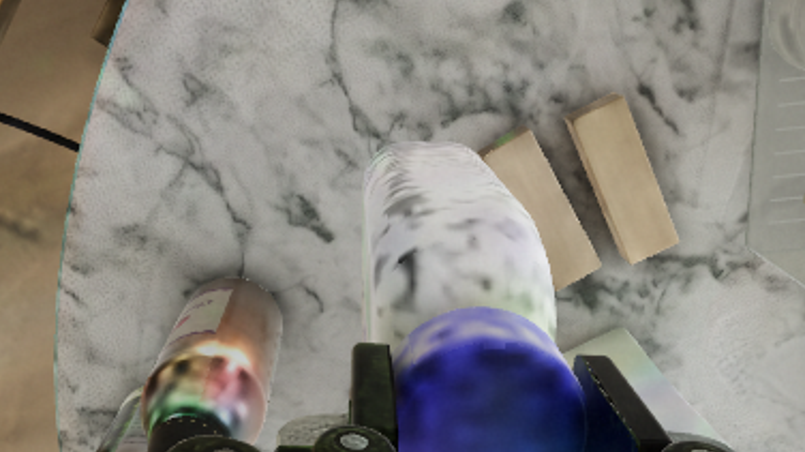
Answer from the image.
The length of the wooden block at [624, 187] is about 7.7 cm.
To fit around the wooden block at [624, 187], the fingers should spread 2.7 cm.
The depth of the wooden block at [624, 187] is 38.3 cm.
